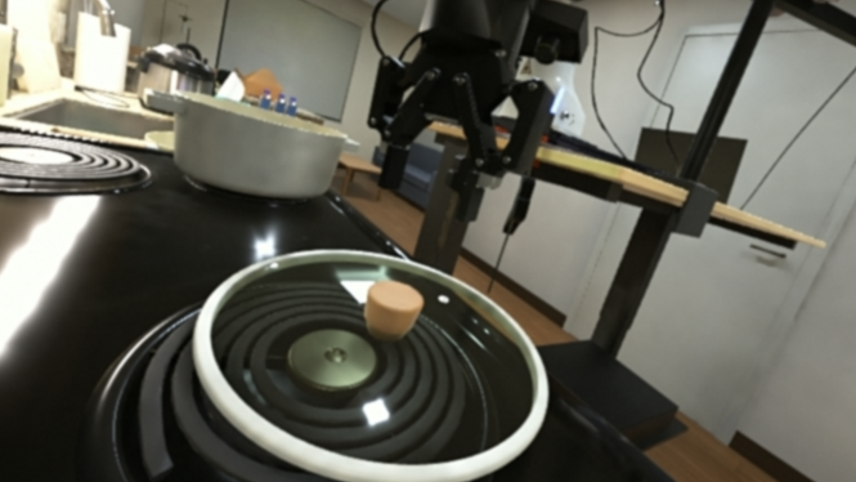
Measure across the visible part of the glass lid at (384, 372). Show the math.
Actual size ~ 21.4 cm
Edges: (195, 325), (545, 413)
Apparent size = sqrt((545 - 195)**2 + (413 - 325)**2) = 361 px
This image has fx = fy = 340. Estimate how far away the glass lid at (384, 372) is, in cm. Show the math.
Distance = focal length * actual size / apparent size = 340 * 21.4 / 361 = 20.2 cm
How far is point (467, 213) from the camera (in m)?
0.24
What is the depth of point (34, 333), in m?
0.19
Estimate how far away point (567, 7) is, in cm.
27.0
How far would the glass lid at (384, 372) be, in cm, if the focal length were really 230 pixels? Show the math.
Distance = focal length * actual size / apparent size = 230 * 21.4 / 361 = 13.6 cm
